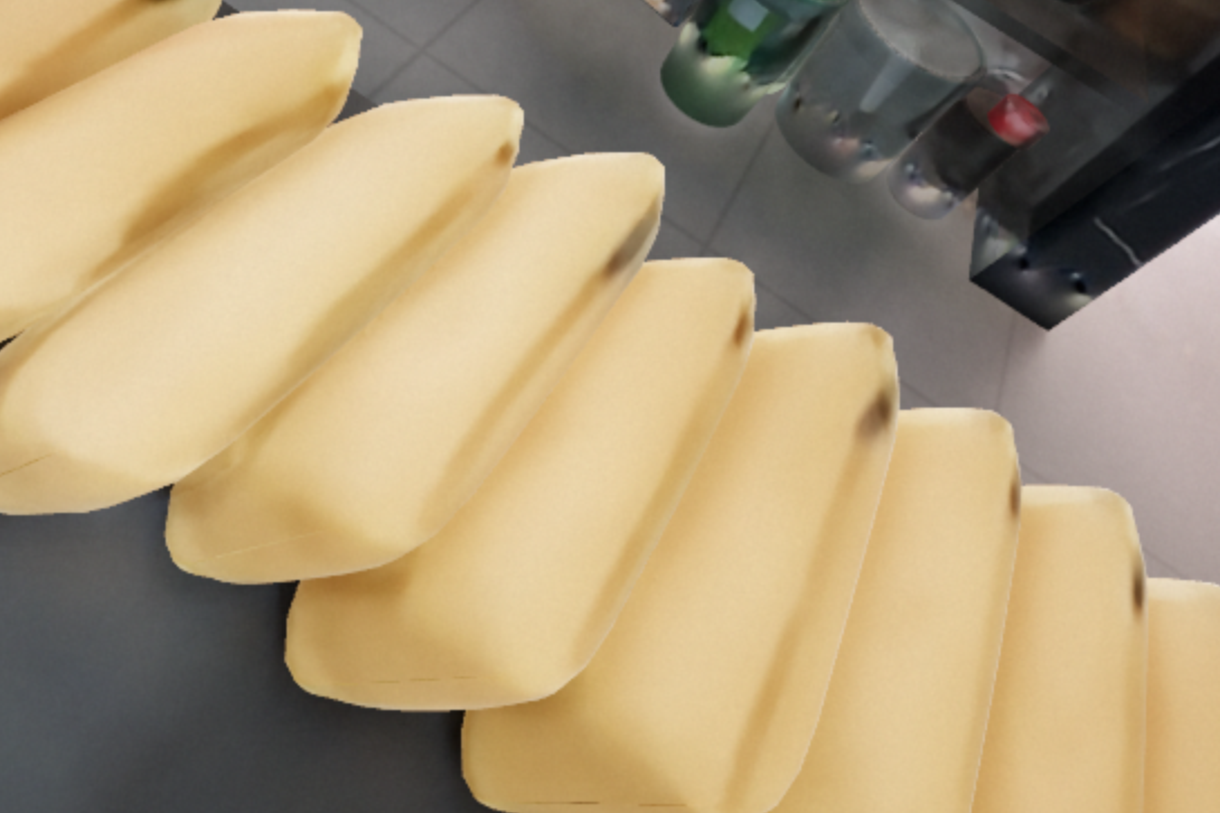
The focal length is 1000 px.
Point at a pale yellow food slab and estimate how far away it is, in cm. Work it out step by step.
Position in the image: (641, 388)
Opposite edges: (355, 704), (754, 335)
Size in pixels = sqrt((754 - 355)^2 + (704 - 335)^2) = 543 px
True size: about 10.1 cm
Depth = focal length * true size / size in pixels = 1000 * 10.1 / 543 = 18.6 cm
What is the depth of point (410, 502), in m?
0.15
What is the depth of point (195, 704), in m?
0.17
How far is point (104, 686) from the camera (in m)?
0.17
